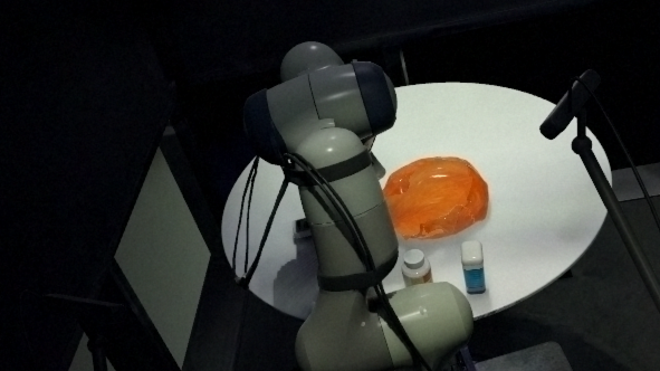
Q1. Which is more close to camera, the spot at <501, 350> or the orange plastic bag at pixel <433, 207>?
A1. Of the spot at <501, 350> and the orange plastic bag at pixel <433, 207>, nearest the camera position is the orange plastic bag at pixel <433, 207>.

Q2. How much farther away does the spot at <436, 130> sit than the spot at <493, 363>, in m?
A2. The depth gap between the spot at <493, 363> and the farther spot at <436, 130> is 0.48 m.

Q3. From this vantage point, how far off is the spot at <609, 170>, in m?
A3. In camera coordinates, the spot at <609, 170> has a depth of 1.62 m.

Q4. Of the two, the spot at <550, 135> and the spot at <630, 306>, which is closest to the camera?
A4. Weighing the spot at <550, 135> against the spot at <630, 306> for camera distance, the nearer is the spot at <550, 135>.

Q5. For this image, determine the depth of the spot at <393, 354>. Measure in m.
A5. Looking through the camera, the spot at <393, 354> is about 0.99 m away.

